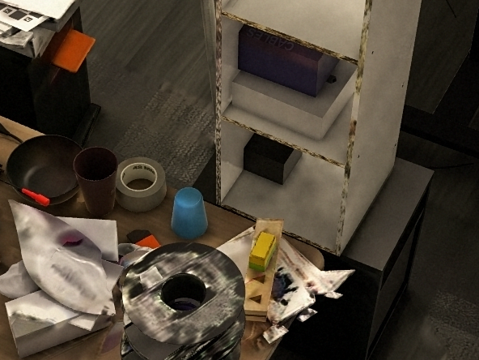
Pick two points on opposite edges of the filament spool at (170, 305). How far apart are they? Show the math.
Actual size ≈ 19.1 cm
Endpoints: (123, 305), (243, 305)
Apparent size = 243 - 123 = 120 px
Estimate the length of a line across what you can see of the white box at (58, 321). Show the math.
Actual size ≈ 9.5 cm
Endpoints: (49, 295), (66, 341)
Apparent size = √((66 - 49)² + (341 - 295)²) = 49 px
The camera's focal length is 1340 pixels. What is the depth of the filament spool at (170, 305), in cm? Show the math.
Depth = focal length × actual size / apparent size = 1340 × 19.1 / 120 = 213.3 cm
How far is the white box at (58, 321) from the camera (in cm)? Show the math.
Depth = focal length × actual size / apparent size = 1340 × 9.5 / 49 = 259.8 cm
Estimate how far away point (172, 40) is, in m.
4.048
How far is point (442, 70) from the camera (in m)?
3.935
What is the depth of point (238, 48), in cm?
273.7
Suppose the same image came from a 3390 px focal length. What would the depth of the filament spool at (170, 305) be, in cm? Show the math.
Depth = focal length × actual size / apparent size = 3390 × 19.1 / 120 = 539.6 cm
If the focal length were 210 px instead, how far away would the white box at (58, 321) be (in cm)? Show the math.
Depth = focal length × actual size / apparent size = 210 × 9.5 / 49 = 40.7 cm
